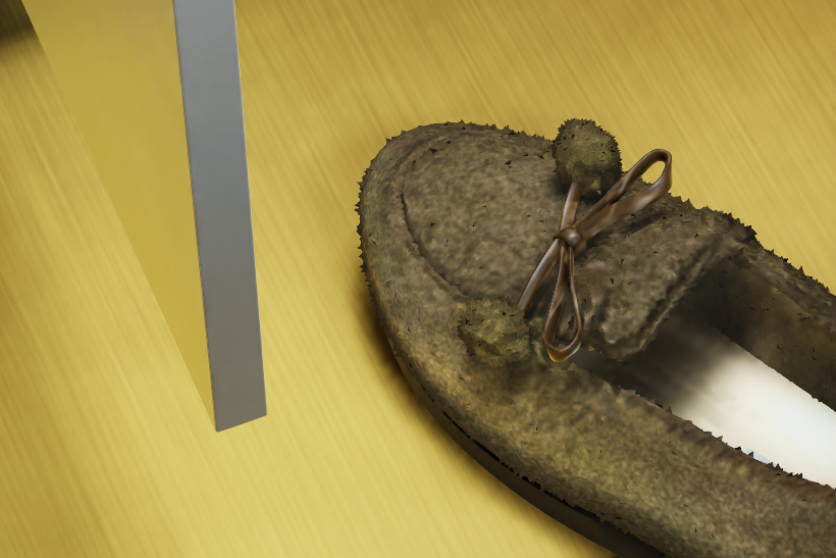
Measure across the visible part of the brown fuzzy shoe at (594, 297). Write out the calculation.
True size ≈ 12.6 cm
Opposite edges: (594, 121), (594, 542)
Size in pixels = 542 − 121 = 421 px
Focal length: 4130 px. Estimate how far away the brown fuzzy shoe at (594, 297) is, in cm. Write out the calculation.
Depth = focal length × true size ÷ size in pixels = 4130 × 12.6 ÷ 421 = 123.6 cm
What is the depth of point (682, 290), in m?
1.197
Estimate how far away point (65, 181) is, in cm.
133.9
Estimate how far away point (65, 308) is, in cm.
131.0
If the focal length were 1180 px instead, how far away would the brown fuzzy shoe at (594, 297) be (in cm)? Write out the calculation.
Depth = focal length × true size ÷ size in pixels = 1180 × 12.6 ÷ 421 = 35.3 cm
